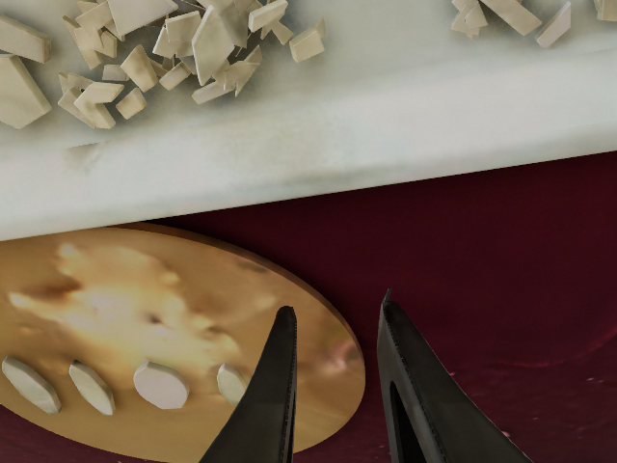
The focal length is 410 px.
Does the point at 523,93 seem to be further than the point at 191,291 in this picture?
No

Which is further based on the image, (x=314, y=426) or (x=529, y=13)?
(x=314, y=426)

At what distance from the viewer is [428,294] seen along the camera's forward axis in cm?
16.8

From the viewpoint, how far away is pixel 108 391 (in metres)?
0.212

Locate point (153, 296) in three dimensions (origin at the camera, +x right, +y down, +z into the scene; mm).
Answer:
(-63, 27, 167)

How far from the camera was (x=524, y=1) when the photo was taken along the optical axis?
3.83 inches

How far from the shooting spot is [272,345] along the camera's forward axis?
89mm

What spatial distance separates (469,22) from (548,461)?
284 mm

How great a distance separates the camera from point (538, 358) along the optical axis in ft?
0.634

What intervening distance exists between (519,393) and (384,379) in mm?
152

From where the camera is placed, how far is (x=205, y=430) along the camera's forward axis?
24.2 cm

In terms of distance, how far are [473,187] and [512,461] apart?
9.2 centimetres

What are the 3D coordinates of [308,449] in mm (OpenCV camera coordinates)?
(0, 142, 266)

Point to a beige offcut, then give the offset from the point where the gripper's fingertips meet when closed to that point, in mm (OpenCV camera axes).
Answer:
(30, 46), offset (-79, -70, -6)

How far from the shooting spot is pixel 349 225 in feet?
0.481

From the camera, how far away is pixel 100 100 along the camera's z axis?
0.108 metres

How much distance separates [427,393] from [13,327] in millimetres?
190

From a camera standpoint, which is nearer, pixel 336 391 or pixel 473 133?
pixel 473 133
